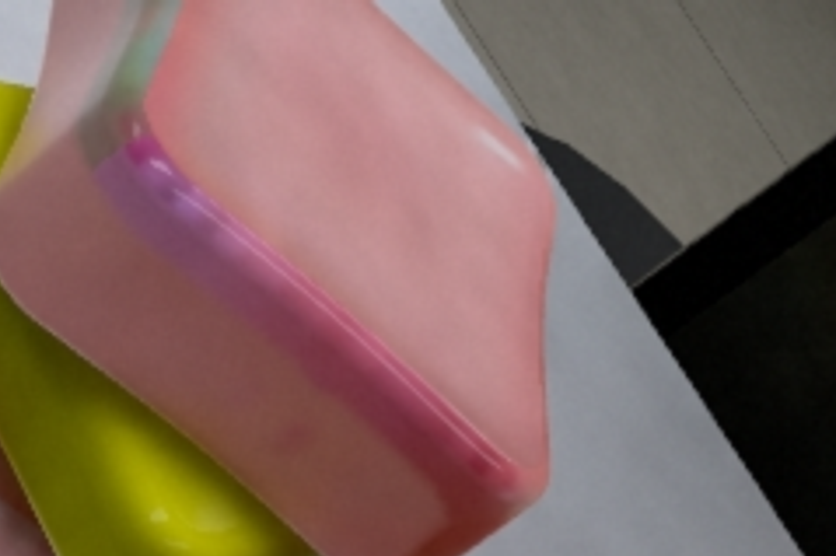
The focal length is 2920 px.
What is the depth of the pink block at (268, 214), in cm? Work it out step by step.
Actual size ≈ 9.9 cm
Opposite edges: (46, 30), (548, 445)
Apparent size = √((548 − 46)² + (445 − 30)²) = 651 px
Depth = focal length × actual size / apparent size = 2920 × 9.9 / 651 = 44.4 cm
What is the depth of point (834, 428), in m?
0.894
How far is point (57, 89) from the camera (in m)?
0.428
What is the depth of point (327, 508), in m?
0.428
